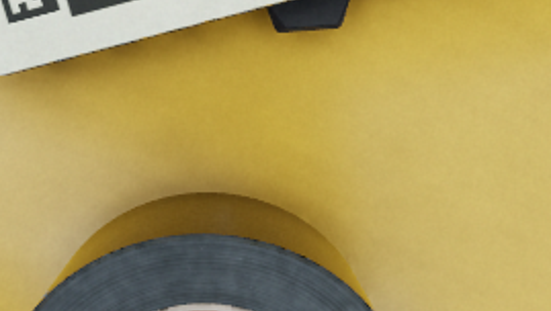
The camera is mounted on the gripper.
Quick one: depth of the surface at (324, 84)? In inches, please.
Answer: 7.8 inches
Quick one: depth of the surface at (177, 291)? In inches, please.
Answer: 6.0 inches
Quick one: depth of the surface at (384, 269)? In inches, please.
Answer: 8.2 inches
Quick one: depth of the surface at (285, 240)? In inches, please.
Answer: 6.4 inches
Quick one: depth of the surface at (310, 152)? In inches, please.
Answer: 7.9 inches
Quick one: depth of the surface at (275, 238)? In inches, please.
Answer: 6.3 inches
